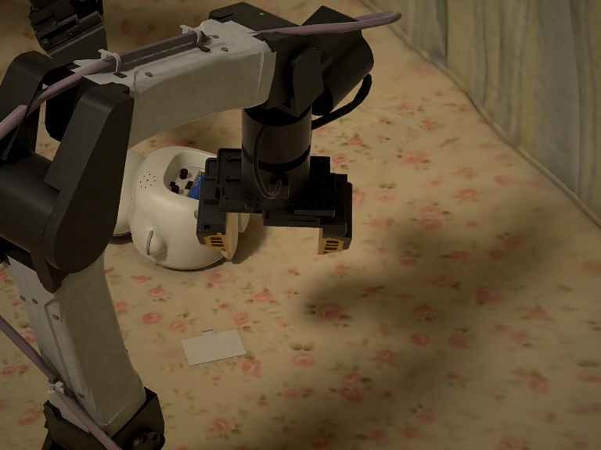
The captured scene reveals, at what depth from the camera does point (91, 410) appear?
4.141 ft

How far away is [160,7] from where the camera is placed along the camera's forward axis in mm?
2067

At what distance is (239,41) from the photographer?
123.1 cm

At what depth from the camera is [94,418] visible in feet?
4.16

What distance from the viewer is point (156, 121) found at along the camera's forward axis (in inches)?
46.01

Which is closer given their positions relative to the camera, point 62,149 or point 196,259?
point 62,149

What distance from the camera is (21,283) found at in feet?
3.86

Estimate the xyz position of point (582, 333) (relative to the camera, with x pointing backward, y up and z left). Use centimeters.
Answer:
(-162.1, -10.5, -27.3)

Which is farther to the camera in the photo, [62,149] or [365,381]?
[365,381]

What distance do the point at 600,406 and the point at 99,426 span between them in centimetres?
50.4

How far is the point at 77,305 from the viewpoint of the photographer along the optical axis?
118.3 cm

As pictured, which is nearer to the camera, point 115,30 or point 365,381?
point 365,381

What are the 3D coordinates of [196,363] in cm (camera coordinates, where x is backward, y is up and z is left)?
(-158.4, -13.2, 9.8)

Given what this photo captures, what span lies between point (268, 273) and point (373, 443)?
0.25 meters

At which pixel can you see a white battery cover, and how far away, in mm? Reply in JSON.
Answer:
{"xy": [228, 344], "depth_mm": 1604}

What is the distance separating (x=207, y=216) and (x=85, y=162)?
34.4cm

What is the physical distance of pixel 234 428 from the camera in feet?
4.99

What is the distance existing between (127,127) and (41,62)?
0.250 ft
